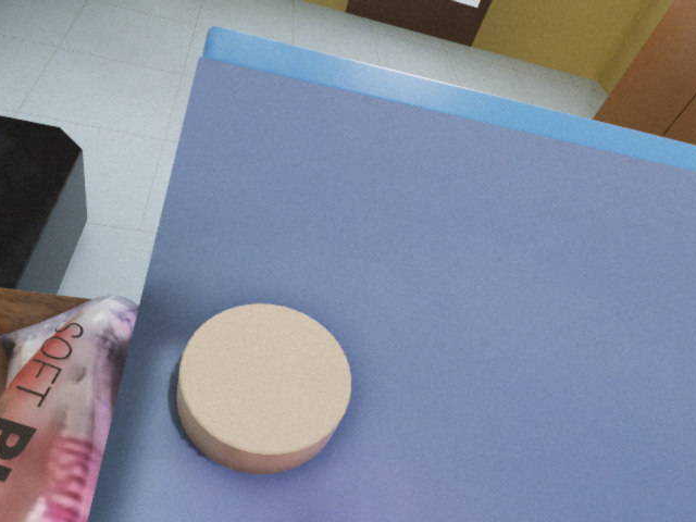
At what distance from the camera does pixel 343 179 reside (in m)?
0.22

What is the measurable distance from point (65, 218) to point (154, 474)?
1164mm

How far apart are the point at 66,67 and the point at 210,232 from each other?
6.302 ft

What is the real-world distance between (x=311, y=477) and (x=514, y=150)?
0.21 meters

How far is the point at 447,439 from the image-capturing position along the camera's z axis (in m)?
0.15

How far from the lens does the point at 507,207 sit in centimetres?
24.5

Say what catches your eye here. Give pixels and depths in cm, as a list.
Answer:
- beige round disc (277,372): 14.0 cm

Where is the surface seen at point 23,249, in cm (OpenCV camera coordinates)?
(-57.3, -2.0, 97.4)

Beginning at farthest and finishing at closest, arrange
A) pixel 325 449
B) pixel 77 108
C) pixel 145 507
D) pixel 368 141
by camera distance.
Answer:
pixel 77 108
pixel 368 141
pixel 325 449
pixel 145 507

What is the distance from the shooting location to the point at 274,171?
0.21m

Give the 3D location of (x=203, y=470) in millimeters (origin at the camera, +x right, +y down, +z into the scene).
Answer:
(-34, 50, 131)

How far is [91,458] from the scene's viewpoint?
0.769 feet

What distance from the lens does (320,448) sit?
0.456ft

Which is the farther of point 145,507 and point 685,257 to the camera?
point 685,257

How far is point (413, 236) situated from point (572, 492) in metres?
0.10

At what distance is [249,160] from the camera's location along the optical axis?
8.49 inches

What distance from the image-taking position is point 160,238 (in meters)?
0.18

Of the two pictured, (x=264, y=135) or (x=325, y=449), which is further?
(x=264, y=135)
